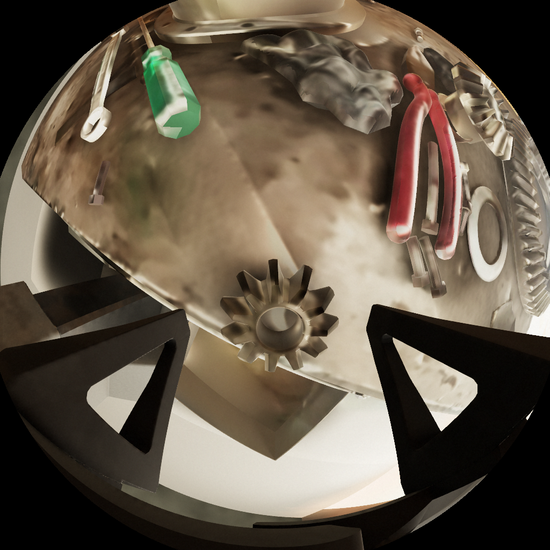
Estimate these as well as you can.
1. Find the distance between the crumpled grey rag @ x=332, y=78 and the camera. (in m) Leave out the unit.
0.067
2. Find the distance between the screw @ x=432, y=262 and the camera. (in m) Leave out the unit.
0.098
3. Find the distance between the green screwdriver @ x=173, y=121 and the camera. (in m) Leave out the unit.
0.072
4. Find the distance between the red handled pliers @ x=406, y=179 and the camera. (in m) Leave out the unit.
0.085
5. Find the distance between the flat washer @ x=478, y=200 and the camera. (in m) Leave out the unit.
0.096
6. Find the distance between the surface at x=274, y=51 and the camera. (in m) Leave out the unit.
0.068
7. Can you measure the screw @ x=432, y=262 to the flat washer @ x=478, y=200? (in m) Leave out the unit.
0.088
